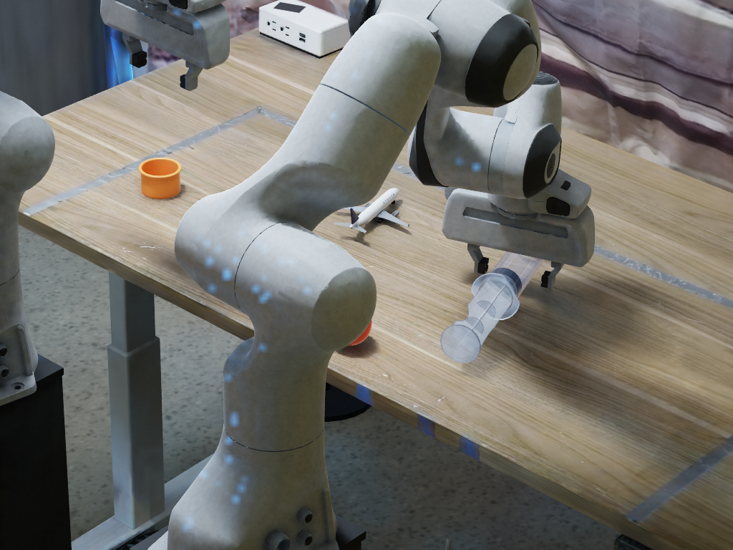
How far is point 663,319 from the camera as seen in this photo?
9.983ft

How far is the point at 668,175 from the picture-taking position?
11.135ft

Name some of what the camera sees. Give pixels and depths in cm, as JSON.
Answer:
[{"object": "white box", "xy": [321, 36], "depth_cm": 370.0}, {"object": "orange cup", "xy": [164, 179], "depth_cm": 328.5}, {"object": "toy plane", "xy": [365, 215], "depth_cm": 322.2}, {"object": "syringe", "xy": [468, 334], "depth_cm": 289.1}]

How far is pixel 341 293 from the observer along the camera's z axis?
236.6cm

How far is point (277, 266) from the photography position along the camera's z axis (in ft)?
7.84

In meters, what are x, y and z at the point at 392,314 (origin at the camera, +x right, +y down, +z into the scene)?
(0.034, 0.051, 3.043)

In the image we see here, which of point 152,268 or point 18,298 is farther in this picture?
point 152,268

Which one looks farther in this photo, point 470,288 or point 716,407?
point 470,288

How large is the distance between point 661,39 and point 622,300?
1.352 ft

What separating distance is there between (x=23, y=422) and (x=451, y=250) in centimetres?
65.1

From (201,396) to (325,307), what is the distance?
83.36 inches

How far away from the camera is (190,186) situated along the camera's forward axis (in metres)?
3.34

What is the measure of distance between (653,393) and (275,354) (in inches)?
25.48

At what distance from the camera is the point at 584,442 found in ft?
9.16

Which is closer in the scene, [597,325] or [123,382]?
[597,325]

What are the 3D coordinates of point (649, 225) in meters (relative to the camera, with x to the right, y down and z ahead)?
(0.395, -0.068, 3.262)

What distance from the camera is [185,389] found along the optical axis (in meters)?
4.47

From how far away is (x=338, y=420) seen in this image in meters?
4.39
